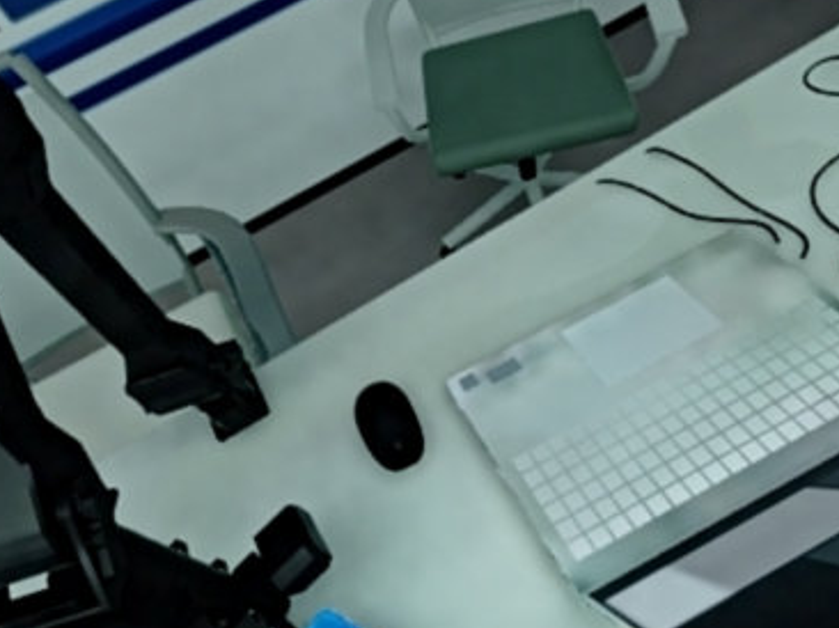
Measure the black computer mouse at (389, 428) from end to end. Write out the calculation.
Actual size ≈ 9.6 cm
Edge pixels: (371, 382), (406, 469)
Apparent size = √((406 - 371)² + (469 - 382)²) = 94 px
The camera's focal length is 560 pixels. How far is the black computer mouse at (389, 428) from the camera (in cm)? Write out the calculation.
Depth = focal length · actual size / apparent size = 560 · 9.6 / 94 = 57.2 cm
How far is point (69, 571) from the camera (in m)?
0.340
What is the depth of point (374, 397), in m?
0.562
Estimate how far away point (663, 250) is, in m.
0.628
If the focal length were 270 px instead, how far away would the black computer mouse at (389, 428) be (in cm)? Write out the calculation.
Depth = focal length · actual size / apparent size = 270 · 9.6 / 94 = 27.6 cm
